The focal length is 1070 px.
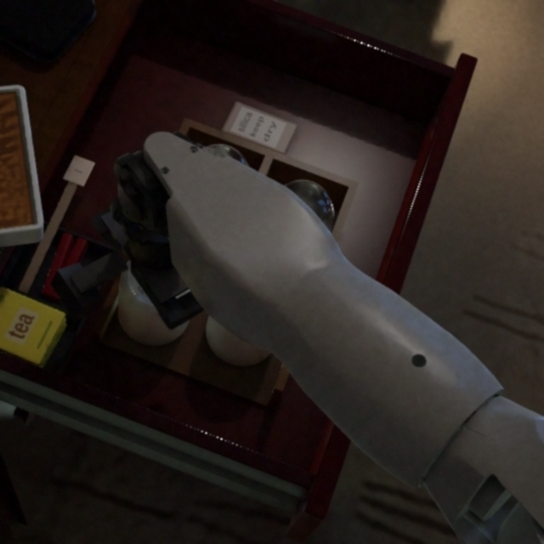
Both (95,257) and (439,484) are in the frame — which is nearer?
(439,484)

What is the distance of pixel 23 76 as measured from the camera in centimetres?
104.8

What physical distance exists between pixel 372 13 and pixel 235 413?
1317mm

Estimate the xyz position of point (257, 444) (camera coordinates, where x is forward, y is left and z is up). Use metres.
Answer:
(1.113, 0.015, -0.178)

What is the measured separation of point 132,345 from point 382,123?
0.415m

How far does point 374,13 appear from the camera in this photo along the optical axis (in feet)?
7.291

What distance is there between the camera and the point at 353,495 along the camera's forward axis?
1.797m

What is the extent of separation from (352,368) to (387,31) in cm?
157.8

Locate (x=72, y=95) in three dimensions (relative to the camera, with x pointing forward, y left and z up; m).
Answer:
(1.047, 0.194, 0.172)

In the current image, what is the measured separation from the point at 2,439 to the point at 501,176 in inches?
47.82

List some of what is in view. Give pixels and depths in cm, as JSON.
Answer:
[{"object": "wooden divider rack", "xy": [189, 358], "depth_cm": 113.6}]

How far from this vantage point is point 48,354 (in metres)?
1.104

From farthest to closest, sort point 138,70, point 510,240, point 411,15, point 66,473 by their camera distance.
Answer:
1. point 411,15
2. point 510,240
3. point 66,473
4. point 138,70

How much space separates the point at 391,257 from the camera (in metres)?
1.105

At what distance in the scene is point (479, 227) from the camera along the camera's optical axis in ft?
6.706

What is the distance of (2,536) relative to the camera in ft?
5.555

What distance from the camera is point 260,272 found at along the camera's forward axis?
78.1cm

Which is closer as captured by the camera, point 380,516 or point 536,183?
point 380,516
